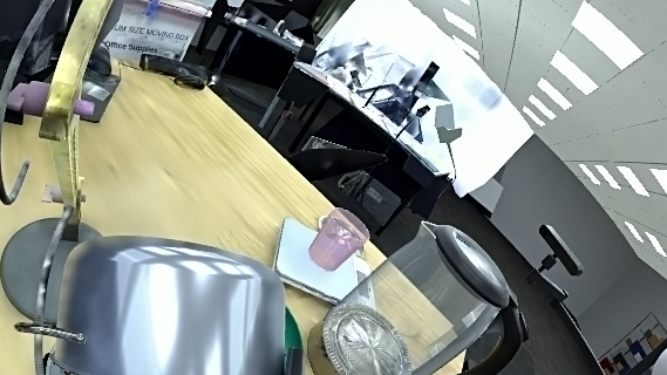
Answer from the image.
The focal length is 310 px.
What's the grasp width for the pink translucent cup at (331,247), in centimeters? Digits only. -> 6.2
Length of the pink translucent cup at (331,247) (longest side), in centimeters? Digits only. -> 10.6
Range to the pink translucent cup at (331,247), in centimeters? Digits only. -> 48.0
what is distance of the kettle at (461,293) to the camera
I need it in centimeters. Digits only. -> 27.4
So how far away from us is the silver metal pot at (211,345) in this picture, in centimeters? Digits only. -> 9.6
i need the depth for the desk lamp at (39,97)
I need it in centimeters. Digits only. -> 10.1
